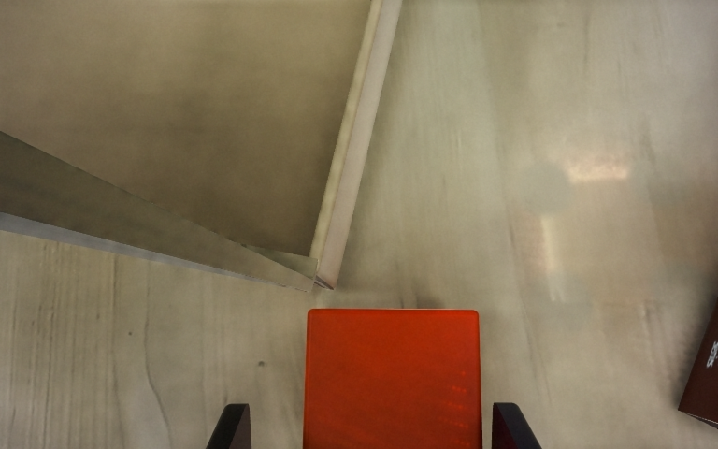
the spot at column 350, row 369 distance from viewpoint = 0.13m
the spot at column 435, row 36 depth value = 0.21m
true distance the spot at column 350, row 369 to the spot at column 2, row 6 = 0.23m
